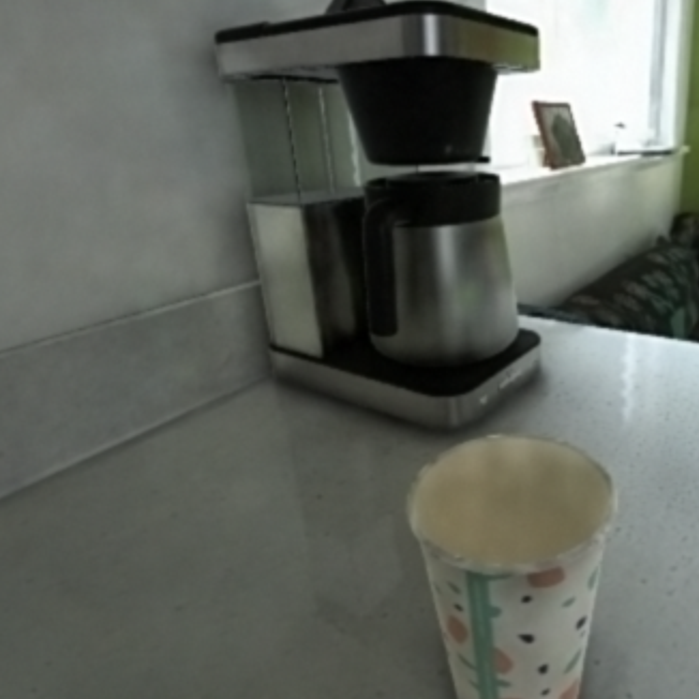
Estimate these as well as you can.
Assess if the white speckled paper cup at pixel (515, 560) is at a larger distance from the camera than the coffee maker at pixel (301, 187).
no
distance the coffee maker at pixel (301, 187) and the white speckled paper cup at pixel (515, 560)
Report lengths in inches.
Close to 15 in.
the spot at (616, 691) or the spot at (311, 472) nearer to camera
Closer: the spot at (616, 691)
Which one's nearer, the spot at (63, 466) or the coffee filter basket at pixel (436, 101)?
It's the coffee filter basket at pixel (436, 101).
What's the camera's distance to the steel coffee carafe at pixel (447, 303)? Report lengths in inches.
About 19 in from the camera.
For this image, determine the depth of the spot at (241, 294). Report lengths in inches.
I'd say 25 in.
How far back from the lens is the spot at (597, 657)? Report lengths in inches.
10 in from the camera.
